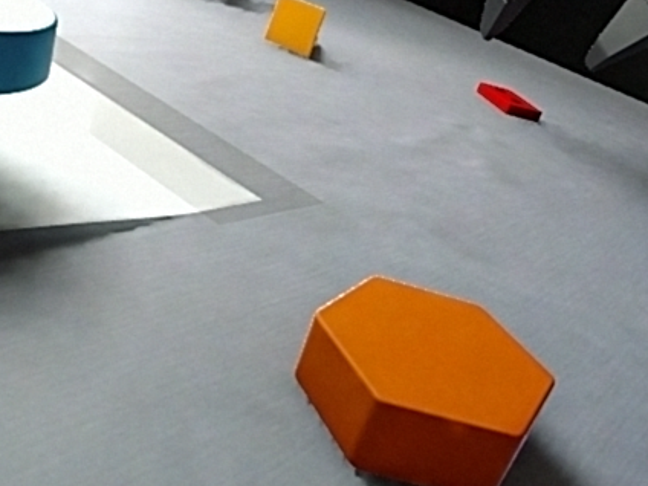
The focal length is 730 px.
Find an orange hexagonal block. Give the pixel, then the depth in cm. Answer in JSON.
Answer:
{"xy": [433, 384], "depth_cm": 13.2}

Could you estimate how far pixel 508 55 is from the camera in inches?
26.08

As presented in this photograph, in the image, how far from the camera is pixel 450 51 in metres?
0.580

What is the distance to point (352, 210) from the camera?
0.764 ft

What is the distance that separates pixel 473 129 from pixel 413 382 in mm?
266

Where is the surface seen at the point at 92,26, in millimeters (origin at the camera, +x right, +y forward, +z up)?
(-102, 327, 97)

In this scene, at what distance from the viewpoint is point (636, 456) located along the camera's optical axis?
0.523 ft

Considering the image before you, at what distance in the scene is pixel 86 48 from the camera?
0.975 ft

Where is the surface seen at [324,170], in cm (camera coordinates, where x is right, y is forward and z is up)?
(0.1, 25.7, 2.6)

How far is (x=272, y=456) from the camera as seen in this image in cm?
12.8

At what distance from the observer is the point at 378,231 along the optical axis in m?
0.224

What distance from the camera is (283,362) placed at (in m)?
0.152
